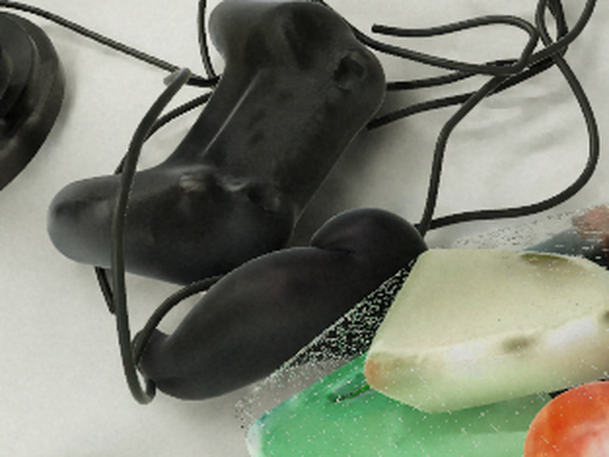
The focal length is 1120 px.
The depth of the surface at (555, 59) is 46.4 centimetres.
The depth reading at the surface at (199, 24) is 55.0 centimetres.
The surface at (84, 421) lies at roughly 43.2 centimetres from the camera.
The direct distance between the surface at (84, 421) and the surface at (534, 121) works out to 22.3 centimetres.
